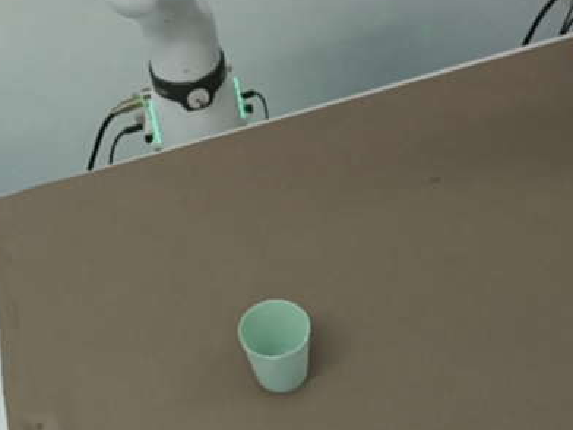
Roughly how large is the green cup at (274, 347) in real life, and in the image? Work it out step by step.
Physical size: about 10.4 cm
Edges: (274, 299), (274, 391)
Apparent size = 391 - 299 = 92 px
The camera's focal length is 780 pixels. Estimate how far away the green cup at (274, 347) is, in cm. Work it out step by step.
Depth = focal length * physical size / apparent size = 780 * 10.4 / 92 = 88.2 cm
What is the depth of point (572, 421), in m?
0.797
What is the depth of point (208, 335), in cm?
94.5
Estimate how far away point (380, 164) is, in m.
1.078
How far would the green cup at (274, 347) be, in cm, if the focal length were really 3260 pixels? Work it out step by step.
Depth = focal length * physical size / apparent size = 3260 * 10.4 / 92 = 368.5 cm
